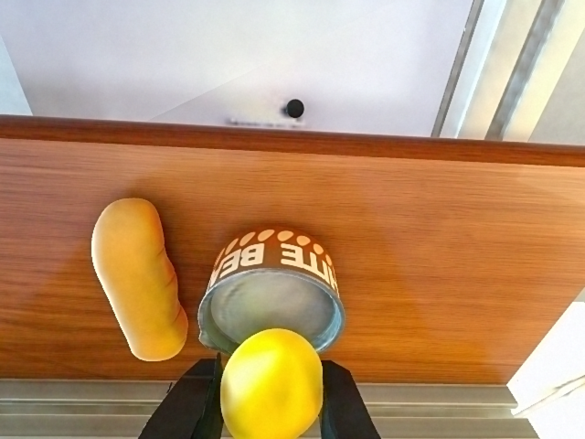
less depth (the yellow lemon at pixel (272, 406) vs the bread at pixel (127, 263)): the yellow lemon
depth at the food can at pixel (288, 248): 13.0 centimeters
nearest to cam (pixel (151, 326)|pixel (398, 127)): pixel (151, 326)
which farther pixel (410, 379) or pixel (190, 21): pixel (410, 379)
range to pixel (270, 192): 13.4 centimeters
